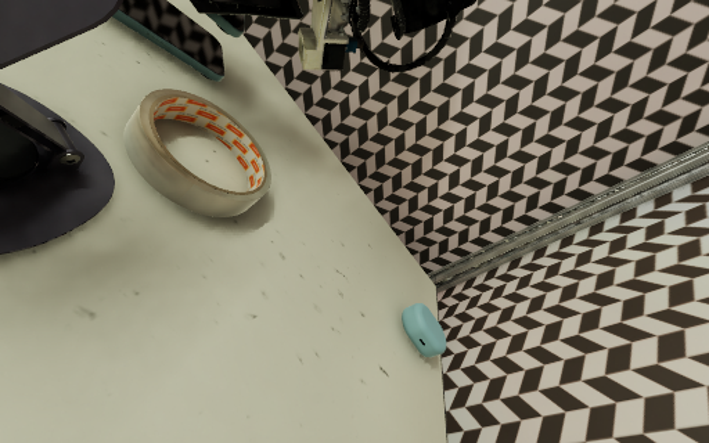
Operator: What distance separates the beige tape roll near column 169, row 177 from the camera in cm?
Robot: 15.4 centimeters
Operator: Camera distance of pixel column 654, row 373 in cm?
Robot: 24.0 centimeters
Operator: Depth difference? pixel column 463, row 320 vs. the phone near column 166, row 32. (Unit: cm)
Robot: 20.1 centimeters
Operator: The beige tape roll near column 169, row 177 is how far from pixel column 297, row 404 in cm?
Robot: 14.9 centimeters
Operator: I want to know how far pixel column 450, row 204 is from the camera. (Unit: cm)
Robot: 48.3 centimeters
Operator: I want to know how far pixel column 297, row 404 is from the camera. (Unit: cm)
Robot: 16.1 centimeters
